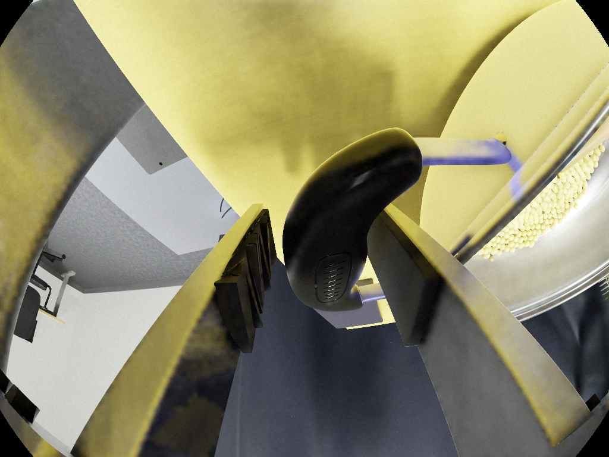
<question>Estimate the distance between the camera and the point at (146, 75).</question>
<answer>about 8.4 centimeters</answer>
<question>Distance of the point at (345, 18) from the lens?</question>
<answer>about 7.1 centimeters</answer>
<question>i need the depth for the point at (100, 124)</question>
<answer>about 11.8 centimeters</answer>
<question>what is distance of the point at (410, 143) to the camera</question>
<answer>about 3.6 centimeters</answer>
